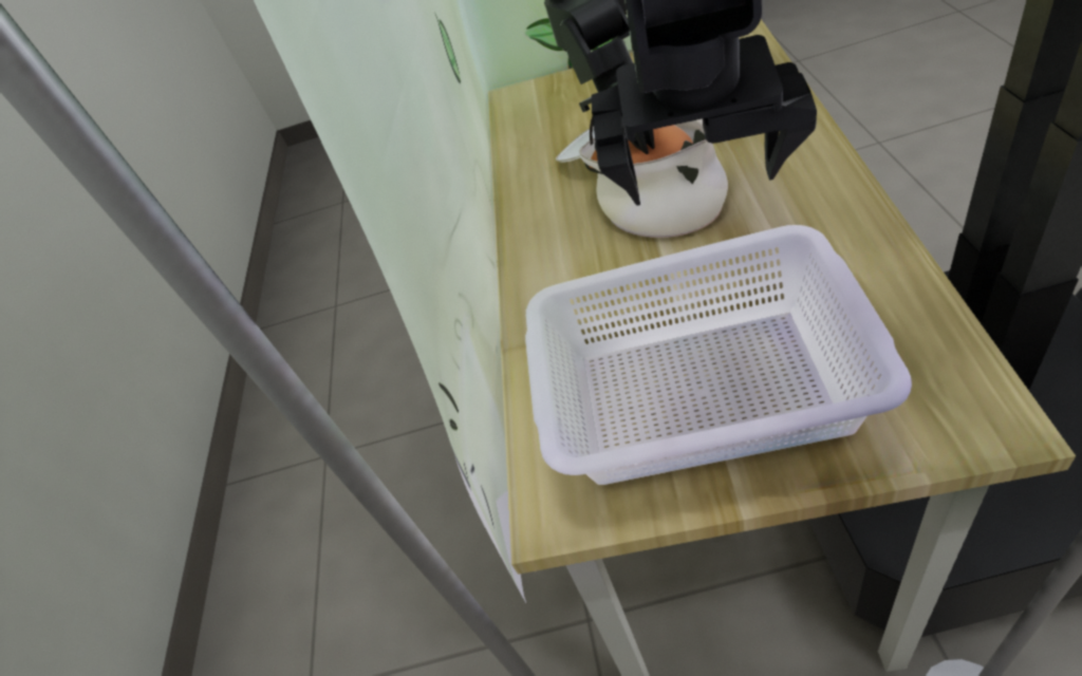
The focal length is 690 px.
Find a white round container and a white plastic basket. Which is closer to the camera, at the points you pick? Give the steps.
White round container: at (666, 196), depth ≈ 93.9 cm
White plastic basket: at (569, 353), depth ≈ 84.8 cm
Depths: 84.8 < 93.9
Closer: white plastic basket
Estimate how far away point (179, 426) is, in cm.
175.9
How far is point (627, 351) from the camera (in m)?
0.866
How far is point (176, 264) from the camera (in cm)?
34.9
